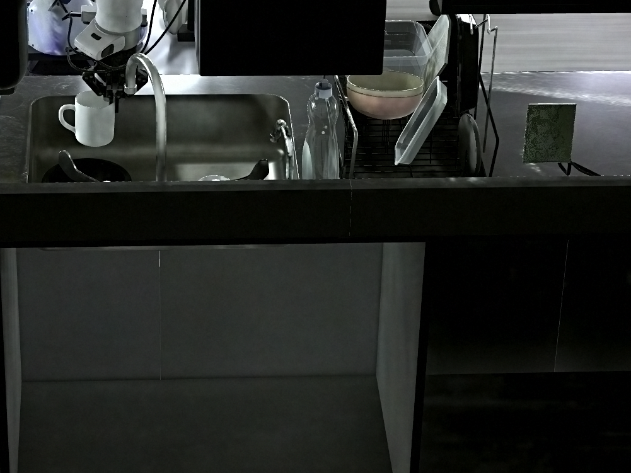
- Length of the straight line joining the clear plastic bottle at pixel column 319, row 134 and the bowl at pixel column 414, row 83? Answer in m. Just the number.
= 0.31
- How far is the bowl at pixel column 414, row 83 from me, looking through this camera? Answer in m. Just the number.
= 4.55
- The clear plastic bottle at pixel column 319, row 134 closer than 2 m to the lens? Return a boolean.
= False
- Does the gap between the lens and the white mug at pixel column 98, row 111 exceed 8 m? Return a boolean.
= False
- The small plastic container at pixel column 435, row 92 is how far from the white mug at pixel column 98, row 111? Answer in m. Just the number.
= 0.66
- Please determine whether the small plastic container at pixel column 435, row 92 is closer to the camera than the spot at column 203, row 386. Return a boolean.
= True
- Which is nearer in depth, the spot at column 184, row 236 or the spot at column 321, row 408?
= spot at column 184, row 236
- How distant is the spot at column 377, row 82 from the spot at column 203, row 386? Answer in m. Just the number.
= 0.98
